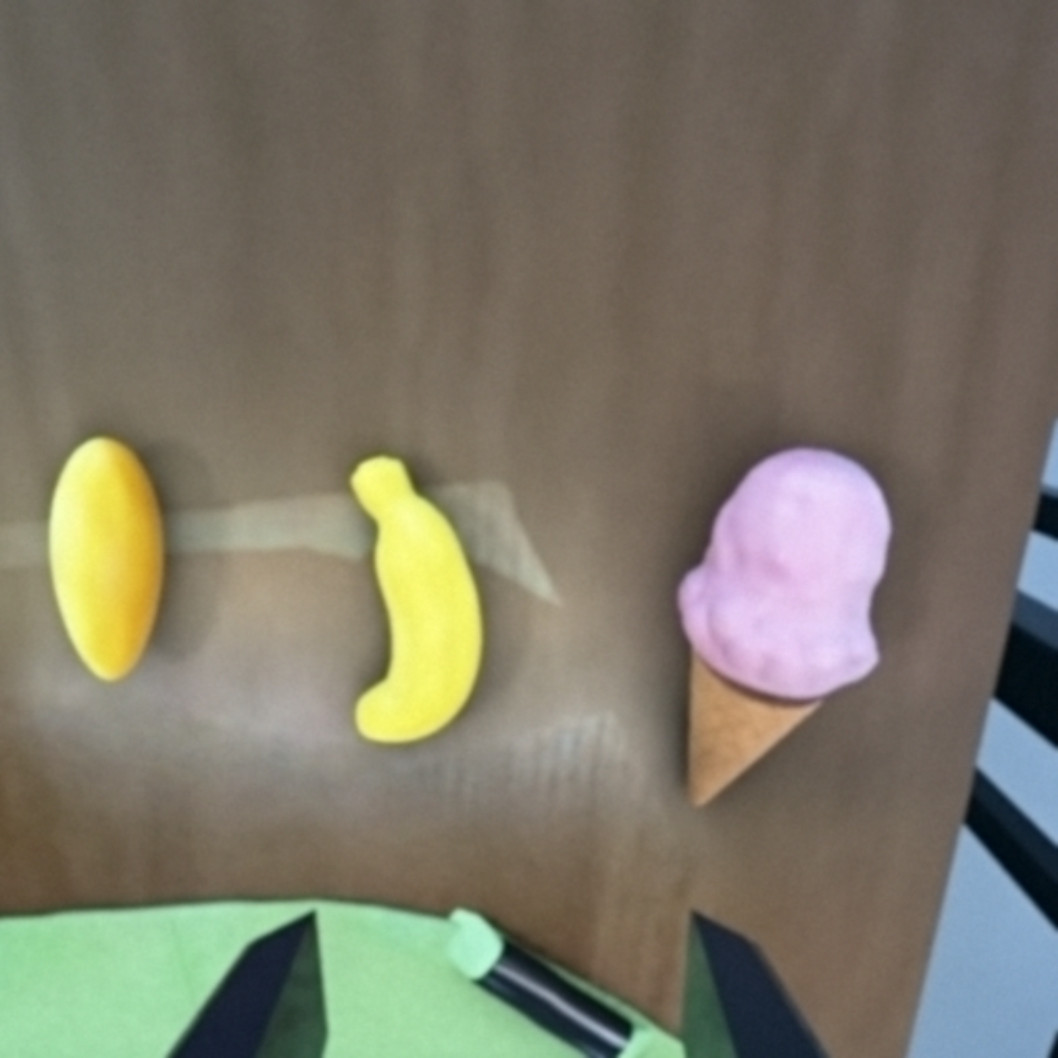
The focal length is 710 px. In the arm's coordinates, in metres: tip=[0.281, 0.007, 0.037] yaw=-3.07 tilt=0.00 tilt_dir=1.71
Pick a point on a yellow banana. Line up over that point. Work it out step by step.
Yellow banana: at (422, 602)
Spot straight below the gripper: (514, 694)
Error right in the picture ≈ -0.021 m
Error up in the picture ≈ 0.036 m
Picture right, in the arm's axes = (cos(yaw), sin(yaw)) = (cos(-3.07), sin(-3.07)) = (-0.997, -0.072)
Picture up, in the arm's axes = (-sin(yaw), cos(yaw)) = (0.072, -0.997)
Move = error right × picture right + error up × picture up = -0.021 × (-0.997, -0.072) + 0.036 × (0.072, -0.997) = (0.024, -0.034) m
Goal = tip + move = (0.281, 0.007) + (0.024, -0.034) = (0.305, -0.027) m
Distance to move = √(0.024² + (-0.034)²) = 0.042 m
Lined up before the move (within 0.02 m)? 0.042 ≥ 0.02, so no
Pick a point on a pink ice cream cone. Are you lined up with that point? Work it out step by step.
Pink ice cream cone: at (820, 508)
Spot straight below the gripper: (514, 694)
Error right in the picture ≈ 0.062 m
Error up in the picture ≈ 0.061 m
Picture right, in the arm's axes = (cos(yaw), sin(yaw)) = (cos(-3.07), sin(-3.07)) = (-0.997, -0.072)
Picture up, in the arm's axes = (-sin(yaw), cos(yaw)) = (0.072, -0.997)
Move = error right × picture right + error up × picture up = 0.062 × (-0.997, -0.072) + 0.061 × (0.072, -0.997) = (-0.057, -0.065) m
Goal = tip + move = (0.281, 0.007) + (-0.057, -0.065) = (0.224, -0.058) m
Distance to move = √((-0.057)² + (-0.065)²) = 0.086 m
Lined up (within 0.02 m)? 0.086 ≥ 0.02, so no
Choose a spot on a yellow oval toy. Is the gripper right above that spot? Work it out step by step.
Yellow oval toy: at (114, 549)
Spot straight below the gripper: (514, 694)
Error right in the picture ≈ -0.089 m
Error up in the picture ≈ 0.047 m
Picture right, in the arm's axes = (cos(yaw), sin(yaw)) = (cos(-3.07), sin(-3.07)) = (-0.997, -0.072)
Picture up, in the arm's axes = (-sin(yaw), cos(yaw)) = (0.072, -0.997)
Move = error right × picture right + error up × picture up = -0.089 × (-0.997, -0.072) + 0.047 × (0.072, -0.997) = (0.092, -0.040) m
Goal = tip + move = (0.281, 0.007) + (0.092, -0.040) = (0.373, -0.033) m
Distance to move = √(0.092² + (-0.040)²) = 0.100 m
Lined up (within 0.02 m)? 0.100 ≥ 0.02, so no
